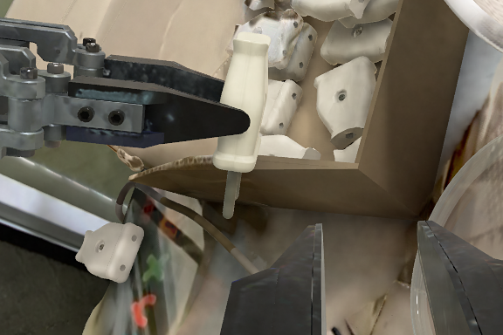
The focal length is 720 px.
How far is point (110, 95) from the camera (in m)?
0.24
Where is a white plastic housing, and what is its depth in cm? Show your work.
Location: (244, 71)
Endpoints: (233, 170), (252, 33)
Apparent size = √((252 − 233)² + (170 − 33)²) = 138 px
True size ≈ 5.2 cm
Distance from the camera = focal length × true size ÷ apparent size = 720 × 5.2 ÷ 138 = 27.1 cm
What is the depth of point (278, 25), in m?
0.43
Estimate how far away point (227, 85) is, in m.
0.25
